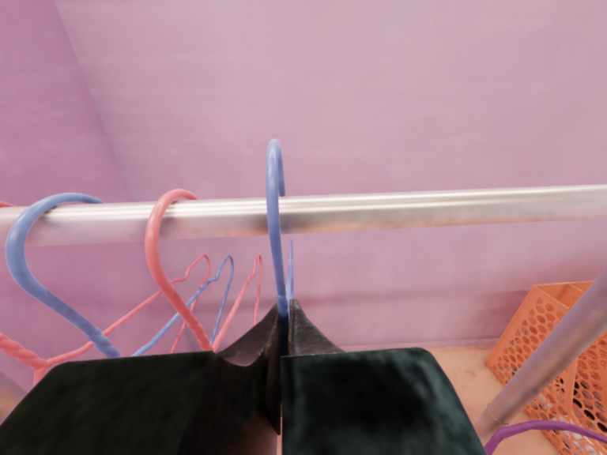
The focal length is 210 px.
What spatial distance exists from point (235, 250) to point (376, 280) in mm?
344

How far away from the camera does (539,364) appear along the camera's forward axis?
198mm

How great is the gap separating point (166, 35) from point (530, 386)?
0.61 metres

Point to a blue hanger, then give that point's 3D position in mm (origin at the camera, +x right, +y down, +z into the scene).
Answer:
[277,166], at (-9, -22, 73)

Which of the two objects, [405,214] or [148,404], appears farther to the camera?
[405,214]

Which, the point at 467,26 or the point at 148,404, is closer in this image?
the point at 148,404

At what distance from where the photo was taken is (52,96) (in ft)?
0.86

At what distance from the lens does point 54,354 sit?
258 mm

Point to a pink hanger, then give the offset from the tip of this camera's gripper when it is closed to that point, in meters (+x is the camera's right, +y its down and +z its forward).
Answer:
(152, 237), offset (-0.047, -0.042, -0.053)

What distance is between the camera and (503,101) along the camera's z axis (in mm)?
344

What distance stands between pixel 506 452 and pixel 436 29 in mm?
773

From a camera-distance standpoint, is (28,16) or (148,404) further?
(28,16)

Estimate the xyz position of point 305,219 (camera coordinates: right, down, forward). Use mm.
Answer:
(1, -4, 95)

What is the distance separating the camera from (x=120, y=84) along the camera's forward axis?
0.31 metres

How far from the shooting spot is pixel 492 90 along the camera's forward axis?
336mm

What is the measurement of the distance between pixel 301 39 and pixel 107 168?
0.37m

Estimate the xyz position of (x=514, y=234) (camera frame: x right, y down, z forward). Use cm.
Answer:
(47.7, 1.5, 46.5)

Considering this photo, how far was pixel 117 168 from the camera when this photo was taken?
1.175 ft

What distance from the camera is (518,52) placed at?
315 millimetres
